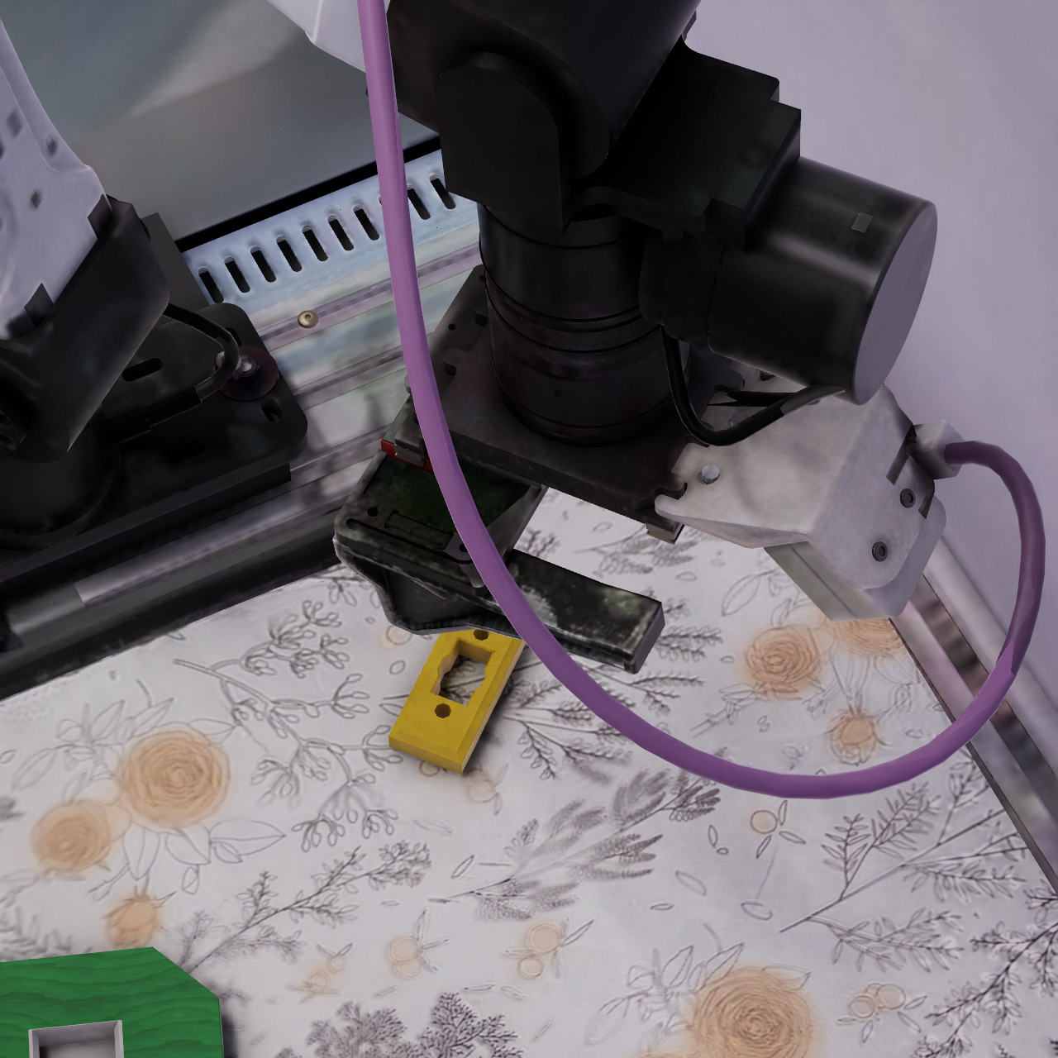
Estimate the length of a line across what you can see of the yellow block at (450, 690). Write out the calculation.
Real size ≈ 2.9 cm
Edges: (419, 675), (491, 711)
Size in the image = √((491 − 419)² + (711 − 675)²) = 80 px
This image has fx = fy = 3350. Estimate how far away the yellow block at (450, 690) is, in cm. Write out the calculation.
Depth = focal length × real size ÷ size in the image = 3350 × 2.9 ÷ 80 = 121.4 cm
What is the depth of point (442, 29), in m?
0.821
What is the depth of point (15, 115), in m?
1.026
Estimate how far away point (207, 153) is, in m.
1.312
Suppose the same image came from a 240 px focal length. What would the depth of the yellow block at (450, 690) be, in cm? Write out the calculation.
Depth = focal length × real size ÷ size in the image = 240 × 2.9 ÷ 80 = 8.7 cm
